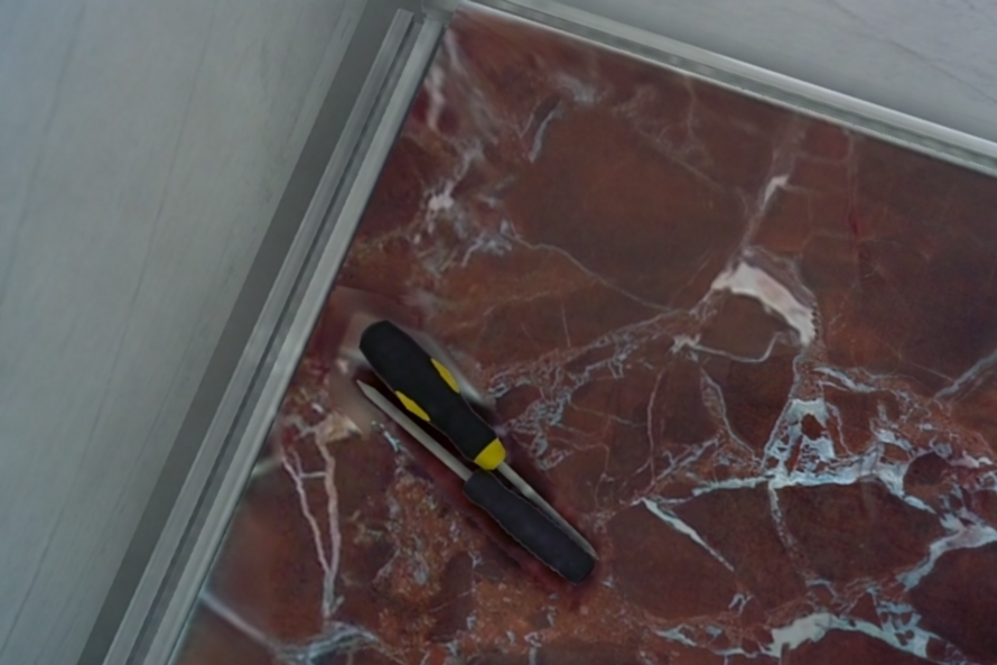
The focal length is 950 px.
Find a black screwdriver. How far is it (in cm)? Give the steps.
Location: (576, 570)
Opposite edges: (357, 382), (587, 575)
Size in the image = √((587 - 357)² + (575 - 382)²) = 300 px
Physical size ≈ 15.7 cm
Depth = focal length · physical size / size in the image = 950 · 15.7 / 300 = 49.7 cm
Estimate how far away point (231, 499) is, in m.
0.501
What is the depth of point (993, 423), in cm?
53.5
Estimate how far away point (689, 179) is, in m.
0.560
